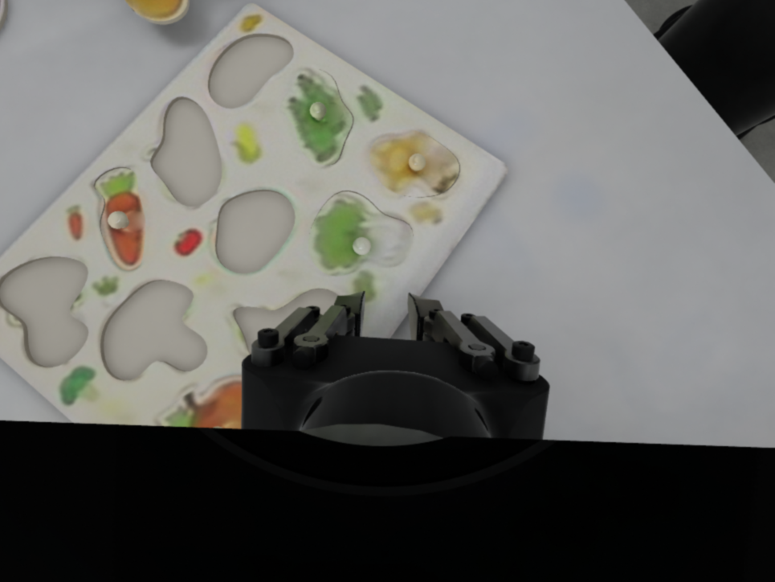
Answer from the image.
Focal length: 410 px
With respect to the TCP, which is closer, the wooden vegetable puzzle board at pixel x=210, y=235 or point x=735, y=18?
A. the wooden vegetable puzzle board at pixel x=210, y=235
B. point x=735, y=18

A

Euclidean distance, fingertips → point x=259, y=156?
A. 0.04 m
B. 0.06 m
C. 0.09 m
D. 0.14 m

D

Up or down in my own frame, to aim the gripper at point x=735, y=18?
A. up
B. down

A

